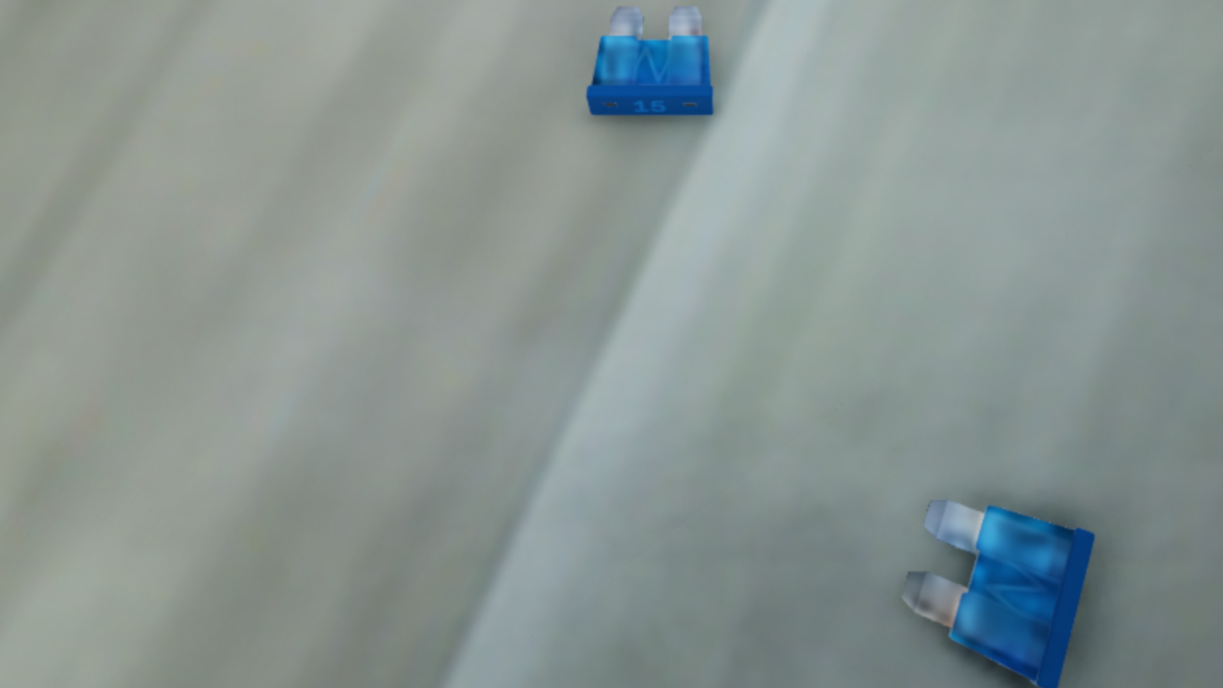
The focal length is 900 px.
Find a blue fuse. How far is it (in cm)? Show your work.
Pixel: (1029, 581)
Edges: (976, 652), (1013, 511)
Size in the image = sqrt((1013 - 976)^2 + (652 - 511)^2) = 146 px
True size ≈ 1.7 cm
Depth = focal length * true size / size in the image = 900 * 1.7 / 146 = 10.5 cm
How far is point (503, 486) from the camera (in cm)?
12.2
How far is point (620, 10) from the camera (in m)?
0.144
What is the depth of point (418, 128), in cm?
14.1
